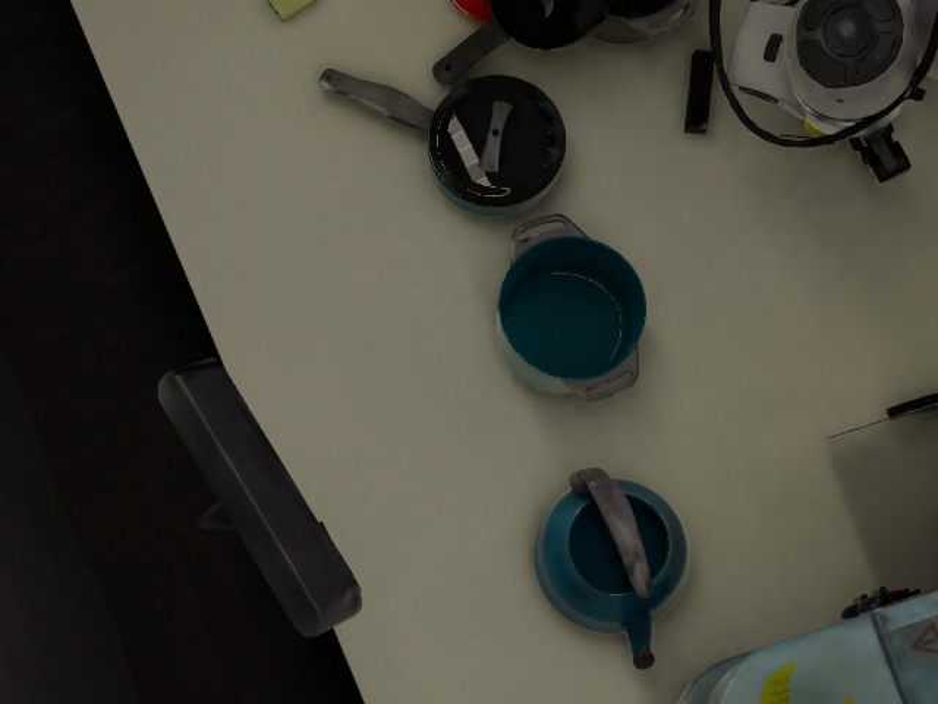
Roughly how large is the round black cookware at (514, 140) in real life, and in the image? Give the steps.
Real size ≈ 11.1 cm
Edges: (427, 140), (565, 140)
Size in pixels = 565 - 427 = 138 px
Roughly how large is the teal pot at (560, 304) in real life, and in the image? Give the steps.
Real size ≈ 12.7 cm
Edges: (561, 392), (581, 231)
Size in pixels = √((581 - 561)² + (392 - 231)²) = 162 px
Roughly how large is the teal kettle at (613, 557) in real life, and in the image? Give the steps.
Real size ≈ 11.9 cm
Edges: (546, 511), (675, 600)
Size in pixels = √((675 - 546)² + (600 - 511)²) = 157 px
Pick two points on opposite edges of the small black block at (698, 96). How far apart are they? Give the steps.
Real size ≈ 7.1 cm
Edges: (695, 133), (703, 50)
Size in pixels = √((703 - 695)² + (133 - 50)²) = 83 px
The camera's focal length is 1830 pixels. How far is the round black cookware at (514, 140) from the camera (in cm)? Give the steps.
Depth = focal length · real size / size in pixels = 1830 · 11.1 / 138 = 147.2 cm
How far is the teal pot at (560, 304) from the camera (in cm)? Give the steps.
Depth = focal length · real size / size in pixels = 1830 · 12.7 / 162 = 143.5 cm
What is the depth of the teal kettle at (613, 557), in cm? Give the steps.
Depth = focal length · real size / size in pixels = 1830 · 11.9 / 157 = 138.7 cm
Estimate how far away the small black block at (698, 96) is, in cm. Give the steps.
Depth = focal length · real size / size in pixels = 1830 · 7.1 / 83 = 156.5 cm
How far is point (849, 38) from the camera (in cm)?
116.3
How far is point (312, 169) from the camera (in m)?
1.510
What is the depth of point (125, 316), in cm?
226.9
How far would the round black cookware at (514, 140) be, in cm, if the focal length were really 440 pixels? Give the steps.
Depth = focal length · real size / size in pixels = 440 · 11.1 / 138 = 35.4 cm
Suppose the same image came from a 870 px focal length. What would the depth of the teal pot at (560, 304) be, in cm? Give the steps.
Depth = focal length · real size / size in pixels = 870 · 12.7 / 162 = 68.2 cm
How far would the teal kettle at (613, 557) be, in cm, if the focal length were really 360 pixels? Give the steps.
Depth = focal length · real size / size in pixels = 360 · 11.9 / 157 = 27.3 cm
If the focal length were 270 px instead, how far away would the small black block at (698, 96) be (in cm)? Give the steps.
Depth = focal length · real size / size in pixels = 270 · 7.1 / 83 = 23.1 cm
